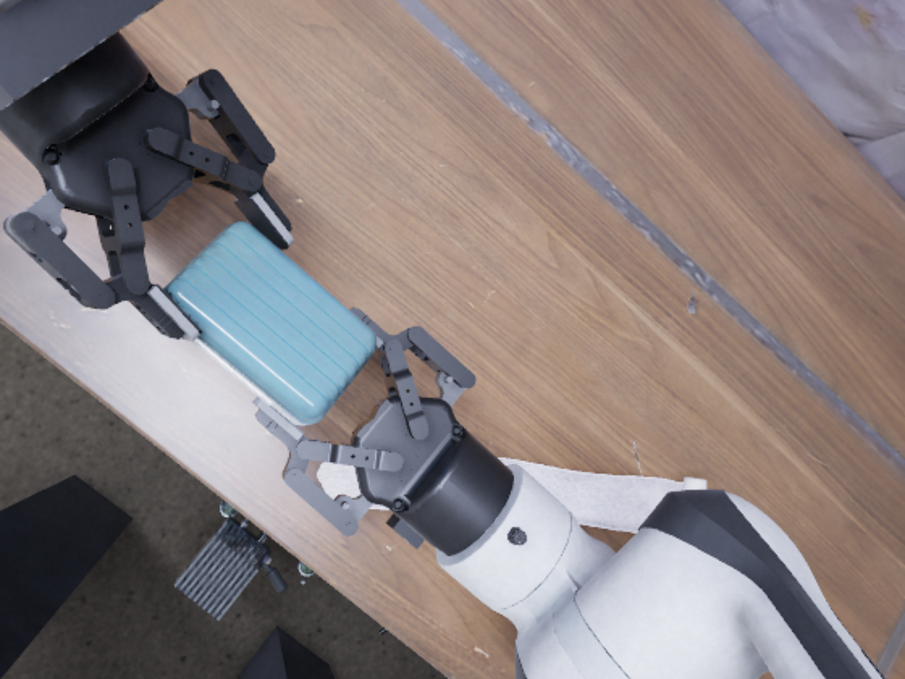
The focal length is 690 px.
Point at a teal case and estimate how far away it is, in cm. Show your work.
Location: (256, 286)
Edge pixels: (192, 259), (344, 391)
Size in pixels = sqrt((344 - 192)**2 + (391 - 259)**2) = 201 px
Real size ~ 11.7 cm
Depth = focal length * real size / size in pixels = 690 * 11.7 / 201 = 40.2 cm
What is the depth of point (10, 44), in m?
0.258
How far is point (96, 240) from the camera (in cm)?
57.5
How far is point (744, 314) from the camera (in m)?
0.744
